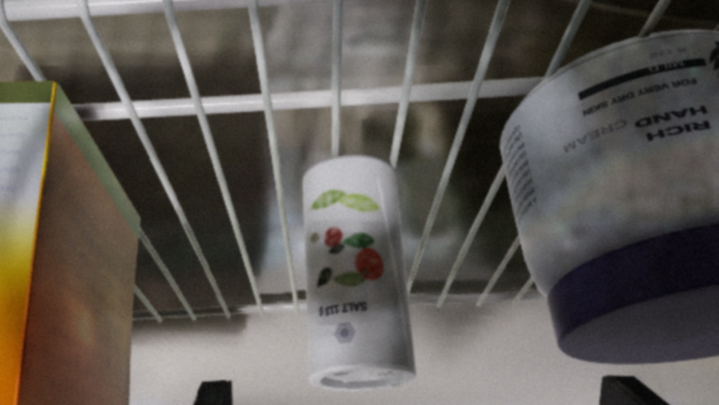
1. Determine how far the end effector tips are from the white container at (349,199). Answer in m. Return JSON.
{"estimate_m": 0.110}
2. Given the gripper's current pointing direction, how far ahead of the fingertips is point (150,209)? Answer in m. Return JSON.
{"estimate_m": 0.372}
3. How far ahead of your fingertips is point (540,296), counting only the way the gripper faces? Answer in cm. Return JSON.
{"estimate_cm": 28.2}
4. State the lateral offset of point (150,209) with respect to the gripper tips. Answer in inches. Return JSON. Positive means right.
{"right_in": -5.5}
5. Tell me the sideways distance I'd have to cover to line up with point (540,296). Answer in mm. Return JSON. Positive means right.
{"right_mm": 144}
